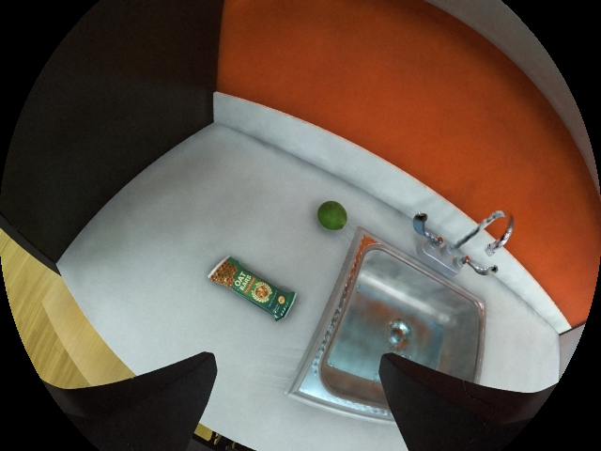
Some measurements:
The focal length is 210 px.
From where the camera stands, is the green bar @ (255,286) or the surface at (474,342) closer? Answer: green bar @ (255,286)
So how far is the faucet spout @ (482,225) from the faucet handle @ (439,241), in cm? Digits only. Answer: 11.0
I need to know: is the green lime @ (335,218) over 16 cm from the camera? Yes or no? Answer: Yes.
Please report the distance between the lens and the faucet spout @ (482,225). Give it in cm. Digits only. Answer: 32.1
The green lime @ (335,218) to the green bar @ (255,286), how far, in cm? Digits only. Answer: 18.9
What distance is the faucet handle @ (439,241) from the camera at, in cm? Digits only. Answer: 39.8
